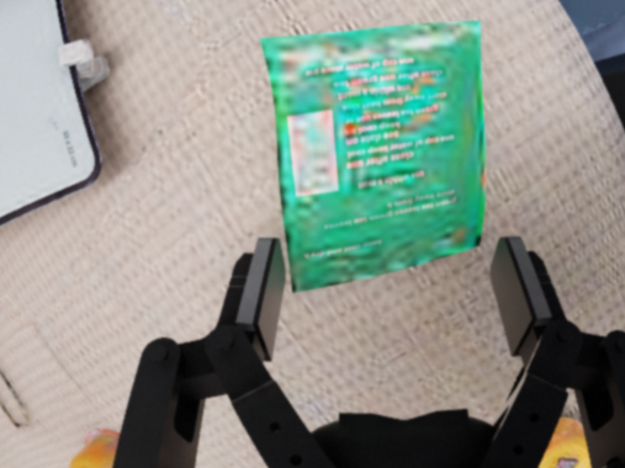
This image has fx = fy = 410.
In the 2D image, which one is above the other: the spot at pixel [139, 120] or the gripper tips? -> the spot at pixel [139, 120]
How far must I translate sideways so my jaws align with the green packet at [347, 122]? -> 15 millimeters left
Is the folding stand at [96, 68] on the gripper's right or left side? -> left
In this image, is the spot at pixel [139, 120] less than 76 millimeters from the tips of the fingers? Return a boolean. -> false
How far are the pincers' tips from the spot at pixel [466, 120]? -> ~57 millimeters
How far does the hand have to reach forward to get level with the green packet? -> ~21 millimeters
